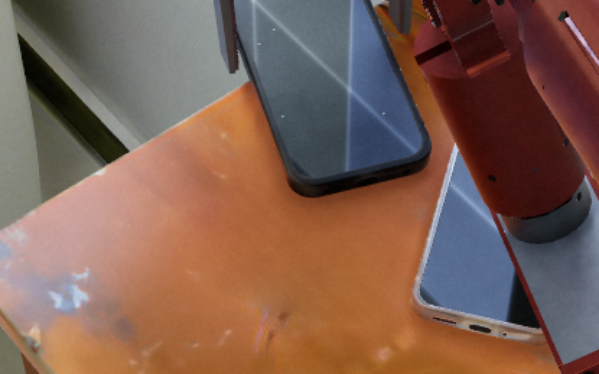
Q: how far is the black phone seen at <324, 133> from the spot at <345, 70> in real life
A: around 5 cm
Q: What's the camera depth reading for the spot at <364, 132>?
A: around 98 cm
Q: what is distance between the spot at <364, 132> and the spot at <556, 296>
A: around 33 cm
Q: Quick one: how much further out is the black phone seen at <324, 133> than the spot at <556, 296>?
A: around 31 cm
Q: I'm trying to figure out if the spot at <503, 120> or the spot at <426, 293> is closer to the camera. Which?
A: the spot at <503, 120>
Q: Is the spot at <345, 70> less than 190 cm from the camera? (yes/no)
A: yes
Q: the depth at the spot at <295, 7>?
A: around 104 cm
